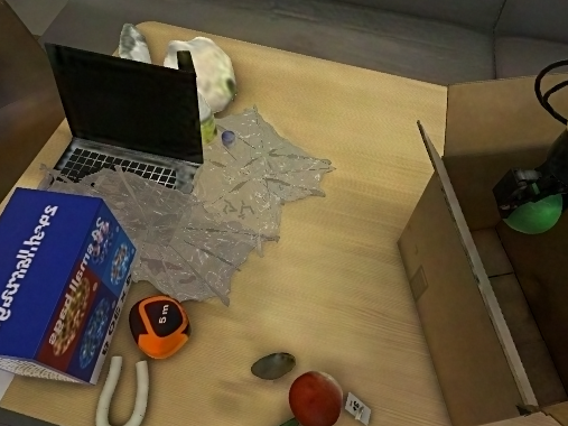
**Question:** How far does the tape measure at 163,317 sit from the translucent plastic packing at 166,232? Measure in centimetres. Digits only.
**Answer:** 16.2

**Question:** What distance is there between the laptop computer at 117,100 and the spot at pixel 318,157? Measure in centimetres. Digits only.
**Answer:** 41.0

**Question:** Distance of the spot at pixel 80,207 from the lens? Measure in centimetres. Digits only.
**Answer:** 63.2

